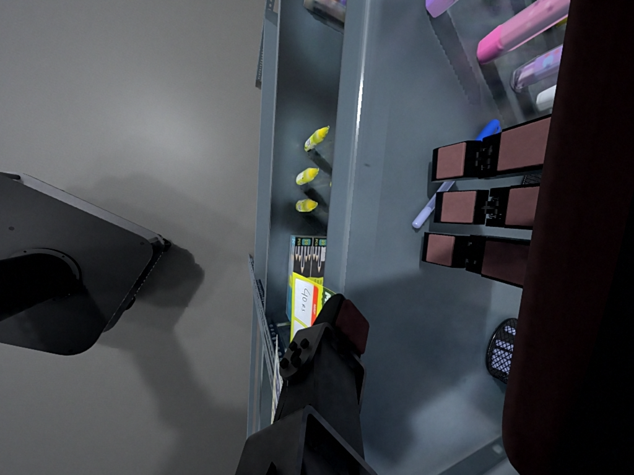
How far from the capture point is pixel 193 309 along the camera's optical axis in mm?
1271

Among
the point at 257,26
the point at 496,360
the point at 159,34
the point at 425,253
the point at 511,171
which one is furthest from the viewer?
the point at 257,26

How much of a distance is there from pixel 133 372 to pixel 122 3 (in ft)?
6.60

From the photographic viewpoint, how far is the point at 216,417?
140.9 centimetres

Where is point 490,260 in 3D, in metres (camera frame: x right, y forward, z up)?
(0.115, 0.130, -0.015)

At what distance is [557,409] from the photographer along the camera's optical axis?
1.2 centimetres

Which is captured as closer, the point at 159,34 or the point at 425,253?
the point at 425,253

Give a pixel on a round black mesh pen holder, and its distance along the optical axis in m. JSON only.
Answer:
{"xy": [497, 332], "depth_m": 0.245}

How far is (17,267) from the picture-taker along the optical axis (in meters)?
0.58

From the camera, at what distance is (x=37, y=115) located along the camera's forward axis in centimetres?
92.6

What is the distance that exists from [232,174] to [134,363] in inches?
51.12

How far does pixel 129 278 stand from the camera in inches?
31.62

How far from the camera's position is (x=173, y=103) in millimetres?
1107

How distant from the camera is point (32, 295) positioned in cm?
58.9

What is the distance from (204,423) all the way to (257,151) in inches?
76.01

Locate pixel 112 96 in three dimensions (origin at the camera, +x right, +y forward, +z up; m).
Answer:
(-1.055, 1.014, 0.729)

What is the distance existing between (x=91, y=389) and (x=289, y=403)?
185.1 centimetres

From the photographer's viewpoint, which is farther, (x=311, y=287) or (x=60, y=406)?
(x=60, y=406)
